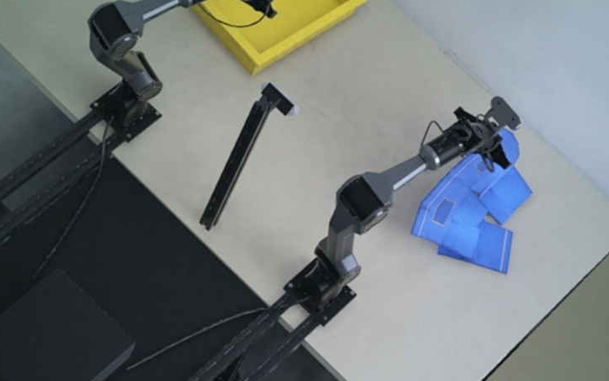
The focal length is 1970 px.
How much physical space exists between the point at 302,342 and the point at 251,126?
54.9 cm

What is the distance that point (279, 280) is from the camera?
432.1 cm

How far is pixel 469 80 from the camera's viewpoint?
15.565 ft

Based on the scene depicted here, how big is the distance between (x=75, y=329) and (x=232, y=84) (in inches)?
30.87

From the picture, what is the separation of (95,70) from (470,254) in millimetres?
943

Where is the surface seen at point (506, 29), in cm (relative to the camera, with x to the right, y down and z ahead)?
(47.2, -37.5, 460.5)

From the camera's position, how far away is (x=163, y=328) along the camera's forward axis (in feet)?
13.756

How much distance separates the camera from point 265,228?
14.368 feet

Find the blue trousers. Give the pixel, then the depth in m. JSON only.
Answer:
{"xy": [492, 243], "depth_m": 4.518}

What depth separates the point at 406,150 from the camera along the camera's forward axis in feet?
15.061

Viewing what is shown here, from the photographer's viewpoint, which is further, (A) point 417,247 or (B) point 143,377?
(A) point 417,247

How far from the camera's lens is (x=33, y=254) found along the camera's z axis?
13.773 feet

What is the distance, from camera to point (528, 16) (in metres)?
4.530

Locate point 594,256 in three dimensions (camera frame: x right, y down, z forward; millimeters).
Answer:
(674, 154, 4583)

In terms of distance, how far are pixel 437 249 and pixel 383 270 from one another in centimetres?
15.0

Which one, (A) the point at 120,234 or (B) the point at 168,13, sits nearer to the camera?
(A) the point at 120,234

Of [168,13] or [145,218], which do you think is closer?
[145,218]

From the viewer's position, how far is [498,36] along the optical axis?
15.216ft
